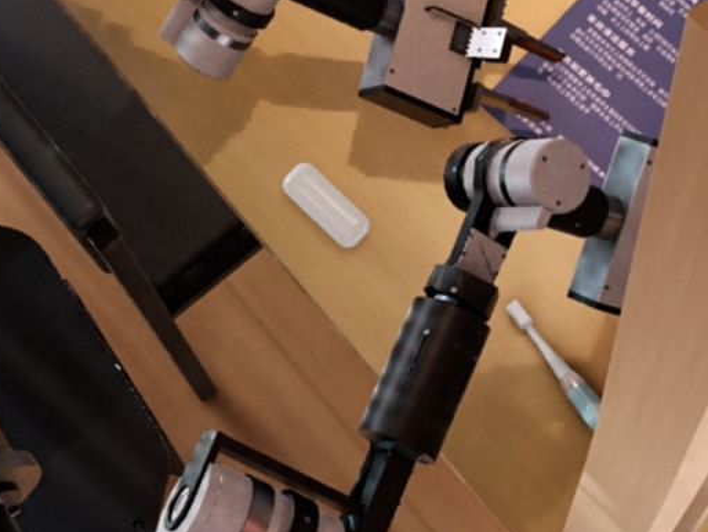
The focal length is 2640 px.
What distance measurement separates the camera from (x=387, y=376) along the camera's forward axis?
6.378ft

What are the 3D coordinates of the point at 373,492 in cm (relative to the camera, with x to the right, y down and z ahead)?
(1.4, 16.4, 191.7)

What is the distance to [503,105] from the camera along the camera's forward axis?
2325 mm

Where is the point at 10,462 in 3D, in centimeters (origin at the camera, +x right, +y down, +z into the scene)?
(-28.8, 16.4, 221.2)

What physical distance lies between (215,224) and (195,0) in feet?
1.762

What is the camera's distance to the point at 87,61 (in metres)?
2.782

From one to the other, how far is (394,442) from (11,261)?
104.2 centimetres

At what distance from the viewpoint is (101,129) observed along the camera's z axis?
2.765m

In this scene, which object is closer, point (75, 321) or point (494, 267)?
point (494, 267)

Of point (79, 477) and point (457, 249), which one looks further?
point (79, 477)

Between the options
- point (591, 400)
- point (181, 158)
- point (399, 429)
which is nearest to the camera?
point (399, 429)

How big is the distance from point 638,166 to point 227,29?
374 millimetres

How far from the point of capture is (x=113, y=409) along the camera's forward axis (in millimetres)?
2835

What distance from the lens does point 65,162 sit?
93.80 inches

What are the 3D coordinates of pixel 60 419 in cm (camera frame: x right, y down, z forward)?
(-31.6, 16.4, 283.6)

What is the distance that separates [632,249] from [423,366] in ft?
0.816

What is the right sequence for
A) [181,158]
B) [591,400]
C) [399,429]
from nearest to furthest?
[399,429], [591,400], [181,158]

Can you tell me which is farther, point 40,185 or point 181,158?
point 181,158

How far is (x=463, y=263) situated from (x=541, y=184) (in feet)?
0.285

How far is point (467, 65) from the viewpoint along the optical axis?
228.5 centimetres

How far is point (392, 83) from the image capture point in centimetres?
224.6

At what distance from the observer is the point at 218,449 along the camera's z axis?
6.163 ft

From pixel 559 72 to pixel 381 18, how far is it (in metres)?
0.221
